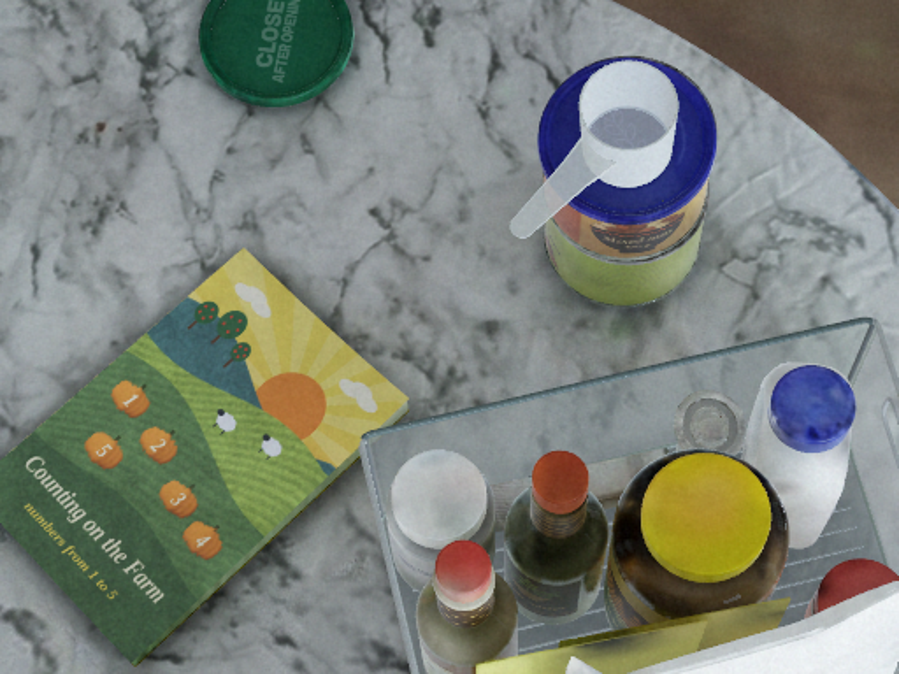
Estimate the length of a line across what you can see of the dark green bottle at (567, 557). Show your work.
Actual size ≈ 4.7 cm
Edges: (504, 552), (603, 561)
Size in the image = √((603 - 504)² + (561 - 552)²) = 99 px
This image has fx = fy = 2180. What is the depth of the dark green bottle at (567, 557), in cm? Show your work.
Depth = focal length × actual size / size in the image = 2180 × 4.7 / 99 = 103.5 cm
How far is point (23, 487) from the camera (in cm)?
112.9
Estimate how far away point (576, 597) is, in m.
1.05
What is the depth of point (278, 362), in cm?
114.6
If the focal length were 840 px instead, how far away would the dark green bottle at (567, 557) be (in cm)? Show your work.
Depth = focal length × actual size / size in the image = 840 × 4.7 / 99 = 39.9 cm
